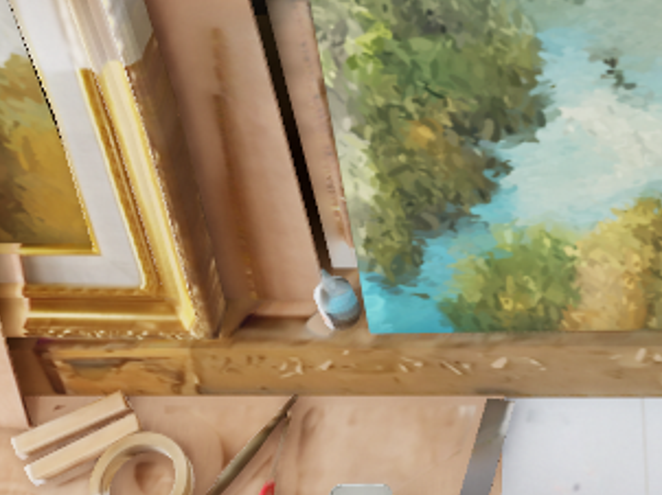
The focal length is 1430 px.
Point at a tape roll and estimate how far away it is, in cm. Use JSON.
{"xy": [112, 454], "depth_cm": 146.7}
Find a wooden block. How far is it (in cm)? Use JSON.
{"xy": [49, 465], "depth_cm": 147.9}
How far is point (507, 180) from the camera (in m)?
1.32
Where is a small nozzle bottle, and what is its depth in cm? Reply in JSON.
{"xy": [340, 303], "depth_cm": 140.6}
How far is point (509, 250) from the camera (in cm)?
136.1
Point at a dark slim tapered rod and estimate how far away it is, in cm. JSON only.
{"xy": [235, 469], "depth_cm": 144.8}
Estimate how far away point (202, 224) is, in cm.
139.0
